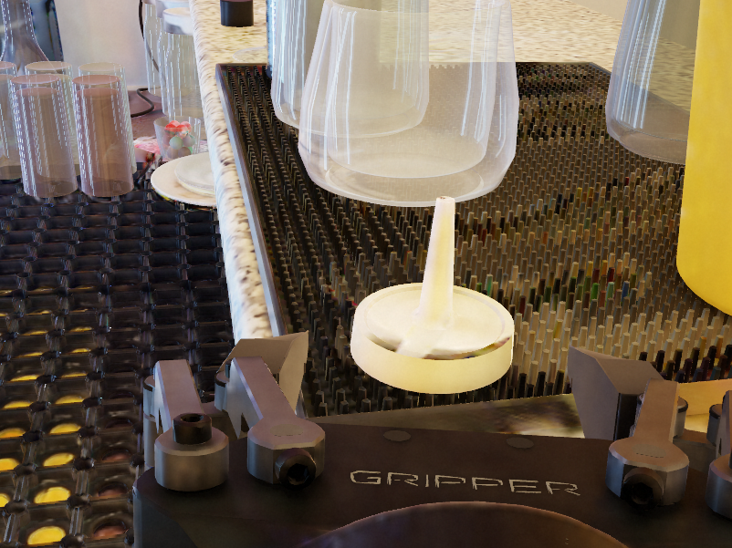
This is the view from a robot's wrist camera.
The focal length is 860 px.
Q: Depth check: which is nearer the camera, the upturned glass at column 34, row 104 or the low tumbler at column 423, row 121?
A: the low tumbler
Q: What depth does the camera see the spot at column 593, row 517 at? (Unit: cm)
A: roughly 11.5 centimetres
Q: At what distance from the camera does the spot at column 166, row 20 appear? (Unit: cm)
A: roughly 130.6 centimetres
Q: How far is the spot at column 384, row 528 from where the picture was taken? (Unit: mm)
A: roughly 90 millimetres
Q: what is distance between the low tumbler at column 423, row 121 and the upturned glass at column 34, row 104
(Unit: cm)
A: roughly 81.3 centimetres
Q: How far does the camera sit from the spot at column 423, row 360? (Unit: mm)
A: roughly 249 millimetres
